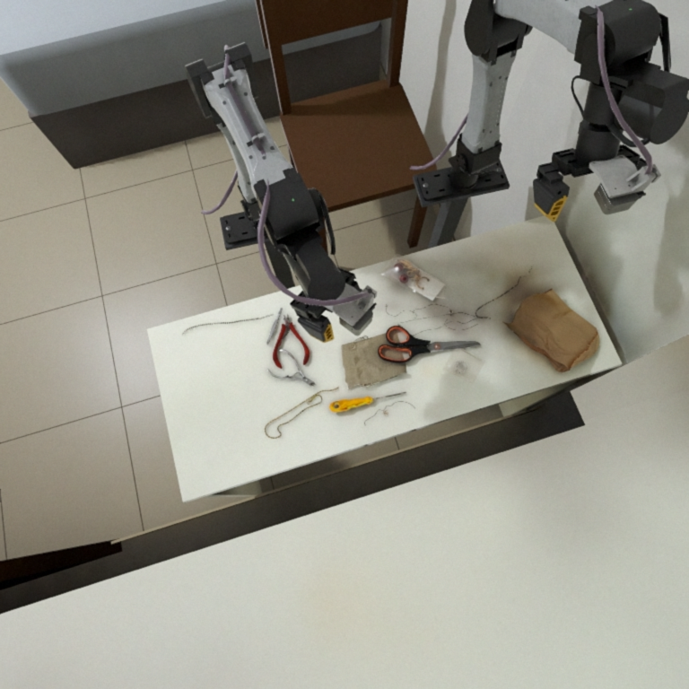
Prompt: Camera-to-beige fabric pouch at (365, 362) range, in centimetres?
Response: About 104.1 cm.

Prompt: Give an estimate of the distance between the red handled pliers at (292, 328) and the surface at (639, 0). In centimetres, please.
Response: About 76.0 cm.

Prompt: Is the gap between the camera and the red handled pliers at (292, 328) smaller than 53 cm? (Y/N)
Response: N.

